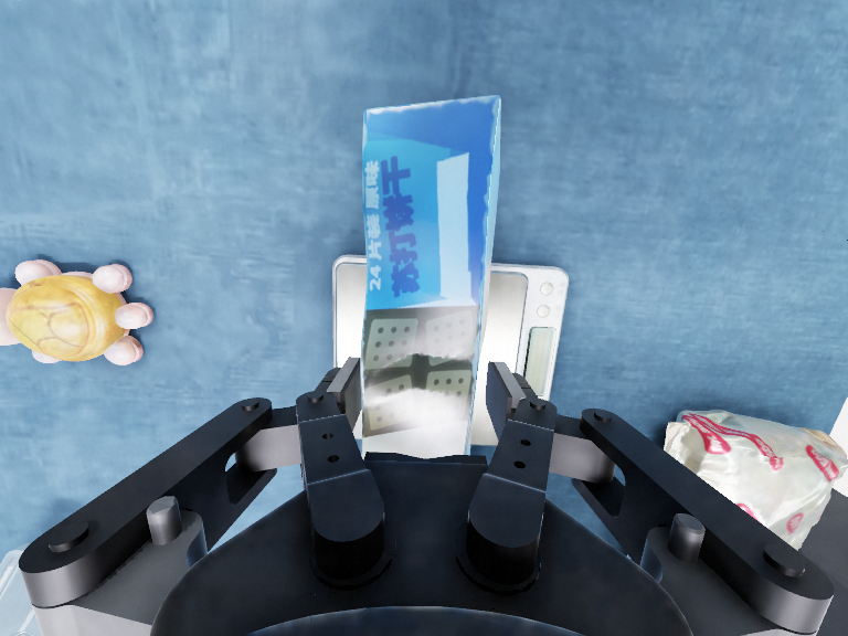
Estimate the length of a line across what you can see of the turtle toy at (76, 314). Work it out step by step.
True span ≈ 4.8 cm
Edge pixels: (75, 360), (77, 271)
Span in the image = sqrt((77 - 75)^2 + (360 - 271)^2) = 89 px
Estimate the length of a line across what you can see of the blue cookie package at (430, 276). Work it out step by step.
True span ≈ 4.9 cm
Edge pixels: (366, 276), (490, 277)
Span in the image = sqrt((490 - 366)^2 + (277 - 276)^2) = 124 px
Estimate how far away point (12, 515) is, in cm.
23.1
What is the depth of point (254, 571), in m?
0.056
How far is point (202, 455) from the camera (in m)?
0.083
